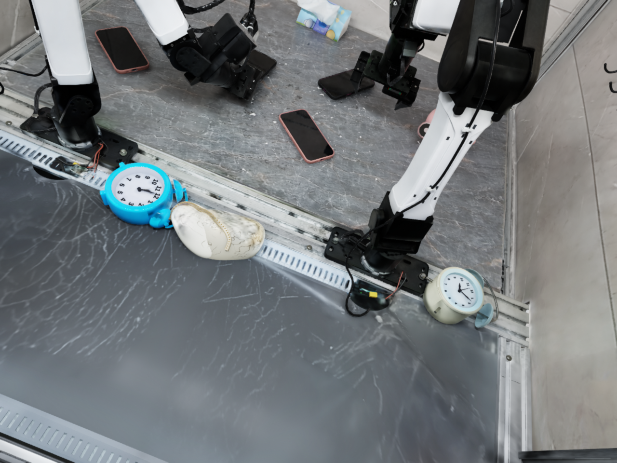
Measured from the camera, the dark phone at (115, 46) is 86.6 cm away.
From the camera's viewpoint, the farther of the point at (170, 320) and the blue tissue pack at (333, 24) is the blue tissue pack at (333, 24).
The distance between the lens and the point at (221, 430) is 52.6 cm.
